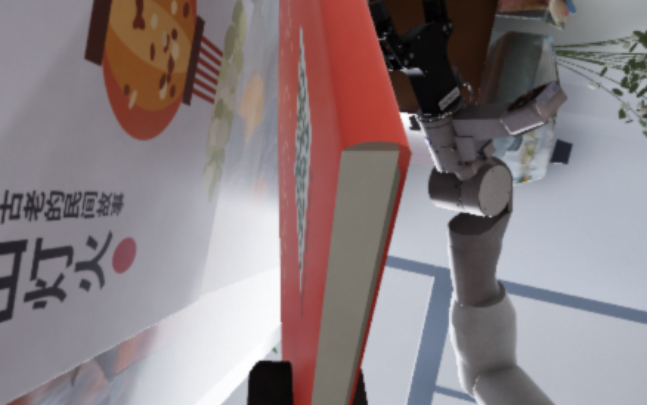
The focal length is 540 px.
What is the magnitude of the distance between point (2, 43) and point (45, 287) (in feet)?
0.236

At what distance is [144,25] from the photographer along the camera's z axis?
0.605 feet

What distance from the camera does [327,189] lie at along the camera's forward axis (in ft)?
0.150

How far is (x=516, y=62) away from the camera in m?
1.024

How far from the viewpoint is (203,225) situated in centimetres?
28.6

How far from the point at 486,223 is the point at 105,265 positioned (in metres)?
0.619

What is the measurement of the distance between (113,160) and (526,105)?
468 millimetres

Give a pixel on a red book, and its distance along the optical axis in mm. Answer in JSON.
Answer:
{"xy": [340, 194], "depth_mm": 40}

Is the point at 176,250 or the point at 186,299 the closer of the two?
the point at 176,250

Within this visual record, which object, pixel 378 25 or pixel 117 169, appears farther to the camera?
pixel 378 25

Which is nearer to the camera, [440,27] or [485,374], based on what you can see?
[440,27]

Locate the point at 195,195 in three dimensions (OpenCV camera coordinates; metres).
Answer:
(-0.064, -0.003, 0.266)

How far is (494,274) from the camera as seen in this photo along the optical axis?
2.470 feet

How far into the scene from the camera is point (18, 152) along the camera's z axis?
0.435 ft

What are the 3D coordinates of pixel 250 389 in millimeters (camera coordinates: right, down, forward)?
(-13, 34, 96)

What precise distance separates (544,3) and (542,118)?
79.0cm

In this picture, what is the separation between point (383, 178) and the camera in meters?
0.039

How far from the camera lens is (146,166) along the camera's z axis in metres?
0.207
